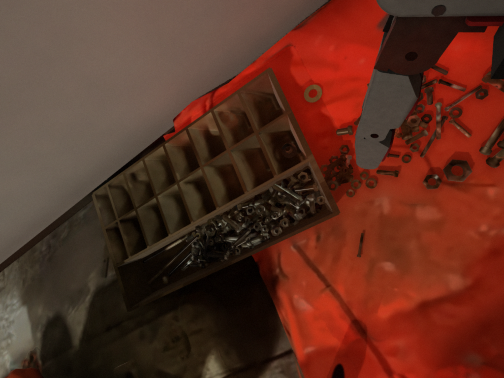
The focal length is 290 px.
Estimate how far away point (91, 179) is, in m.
0.547
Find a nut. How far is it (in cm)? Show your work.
Pixel: (466, 173)
Endpoints: (451, 159), (463, 181)
Span in the image = sqrt((463 - 451)**2 + (181 - 159)**2) = 25 px
Real span ~ 2.5 cm
Depth = focal length * real span / span in the image = 290 * 2.5 / 25 = 29.0 cm
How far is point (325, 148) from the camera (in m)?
0.374
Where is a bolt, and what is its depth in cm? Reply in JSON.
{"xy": [486, 148], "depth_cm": 29.6}
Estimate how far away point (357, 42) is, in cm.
36.8
